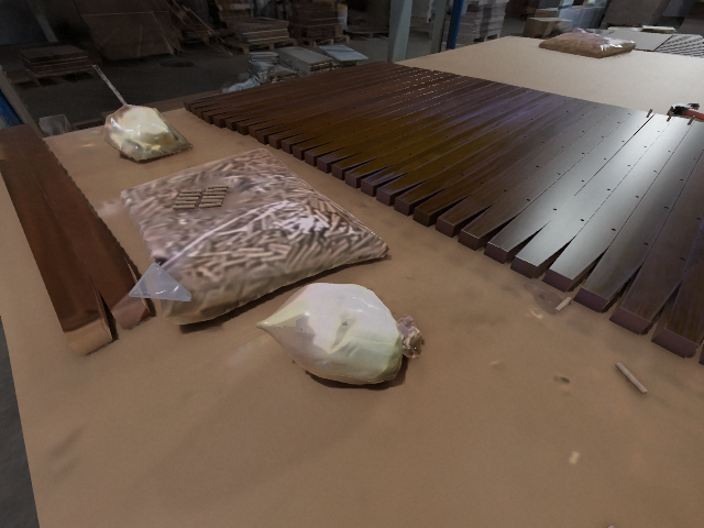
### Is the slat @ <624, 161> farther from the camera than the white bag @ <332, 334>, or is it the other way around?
slat

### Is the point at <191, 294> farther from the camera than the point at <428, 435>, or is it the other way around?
point at <191, 294>

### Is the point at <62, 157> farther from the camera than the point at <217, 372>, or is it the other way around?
point at <62, 157>

